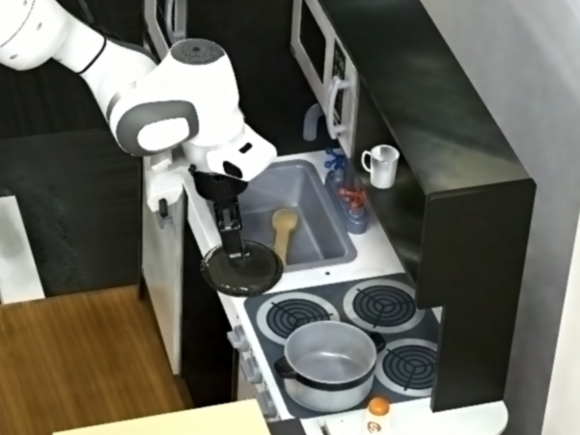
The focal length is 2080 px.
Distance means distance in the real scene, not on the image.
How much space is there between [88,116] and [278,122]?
1624 mm

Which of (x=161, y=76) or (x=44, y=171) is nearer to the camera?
(x=161, y=76)

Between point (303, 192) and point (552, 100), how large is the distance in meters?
0.413

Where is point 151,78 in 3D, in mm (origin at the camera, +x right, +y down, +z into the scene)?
(-184, -184, 2759)

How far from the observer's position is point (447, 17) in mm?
3483

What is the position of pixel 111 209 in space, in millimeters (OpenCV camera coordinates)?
(-385, -17, 4493)

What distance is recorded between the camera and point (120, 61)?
281.7 centimetres

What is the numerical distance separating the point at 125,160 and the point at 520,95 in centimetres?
159.2

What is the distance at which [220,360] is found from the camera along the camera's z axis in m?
3.473

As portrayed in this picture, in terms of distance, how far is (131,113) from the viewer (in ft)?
8.995

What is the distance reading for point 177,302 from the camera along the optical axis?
11.092ft

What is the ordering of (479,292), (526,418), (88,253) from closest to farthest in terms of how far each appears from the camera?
(479,292) < (526,418) < (88,253)

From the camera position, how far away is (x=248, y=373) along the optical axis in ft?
9.591

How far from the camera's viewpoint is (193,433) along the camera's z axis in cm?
204.7

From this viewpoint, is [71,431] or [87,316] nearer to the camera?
[71,431]

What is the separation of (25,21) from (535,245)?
1.003 meters

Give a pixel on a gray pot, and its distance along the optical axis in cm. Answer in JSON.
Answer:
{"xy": [324, 355], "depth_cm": 287.6}

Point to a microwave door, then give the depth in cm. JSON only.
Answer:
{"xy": [339, 81], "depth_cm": 282.7}

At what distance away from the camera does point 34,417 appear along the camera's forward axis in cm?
349.0
